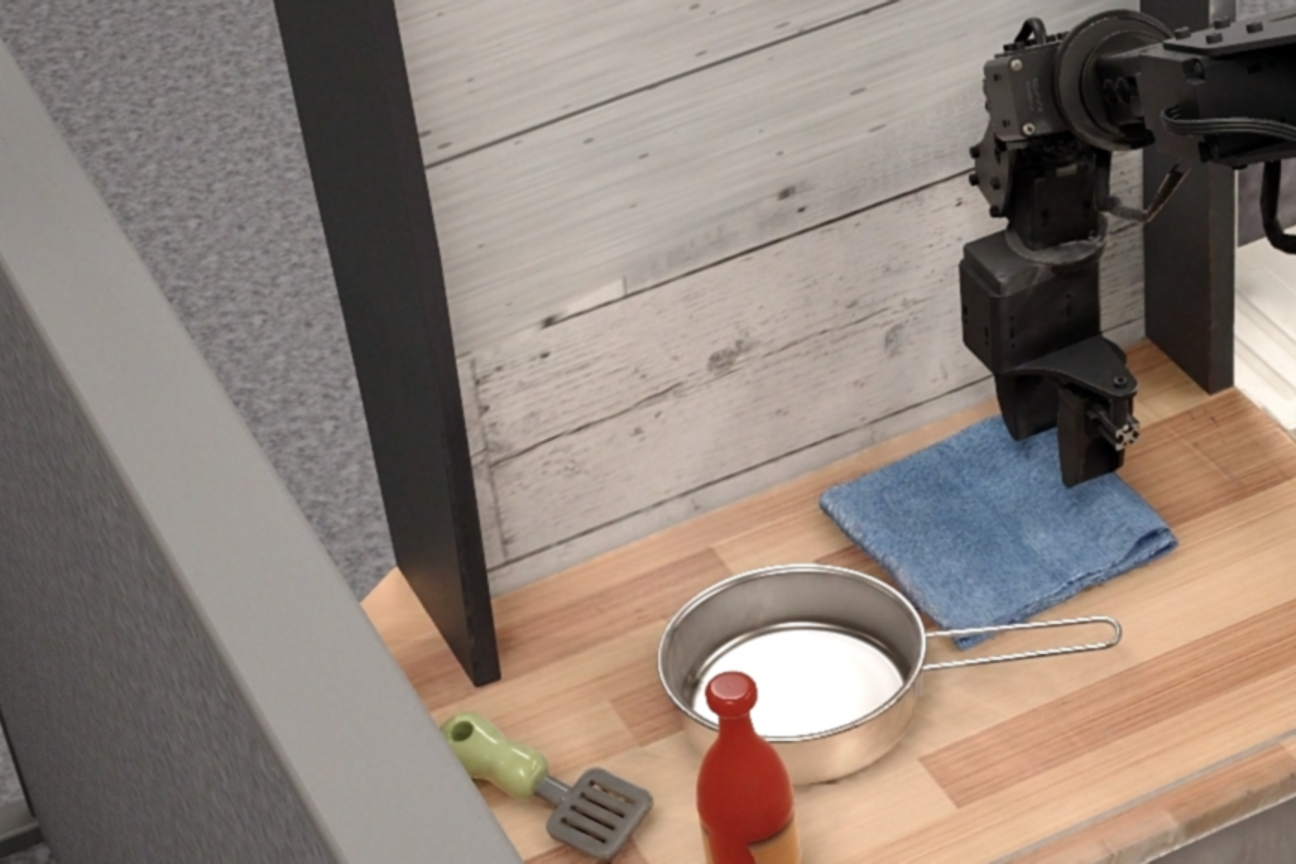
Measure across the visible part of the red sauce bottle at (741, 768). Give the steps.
Physical size ≈ 3.0 cm
Edges: (697, 774), (784, 764)
Size in pixels = √((784 − 697)² + (774 − 764)²) = 88 px
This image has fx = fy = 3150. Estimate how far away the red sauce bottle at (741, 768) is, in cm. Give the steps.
Distance from the camera = focal length × physical size ÷ size in pixels = 3150 × 3.0 ÷ 88 = 107.4 cm
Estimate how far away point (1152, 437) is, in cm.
130.7
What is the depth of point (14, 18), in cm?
289.3
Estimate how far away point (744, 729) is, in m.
1.058
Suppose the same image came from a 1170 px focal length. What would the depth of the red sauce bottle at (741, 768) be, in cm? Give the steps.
Distance from the camera = focal length × physical size ÷ size in pixels = 1170 × 3.0 ÷ 88 = 39.9 cm
